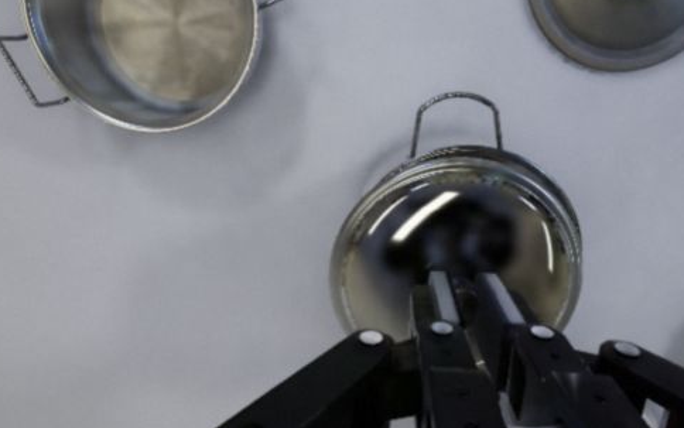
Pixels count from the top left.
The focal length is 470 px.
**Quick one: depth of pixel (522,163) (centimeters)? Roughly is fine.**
18

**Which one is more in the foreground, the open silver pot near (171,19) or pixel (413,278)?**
pixel (413,278)

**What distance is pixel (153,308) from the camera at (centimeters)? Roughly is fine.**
28

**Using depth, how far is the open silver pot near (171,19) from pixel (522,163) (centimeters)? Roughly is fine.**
18

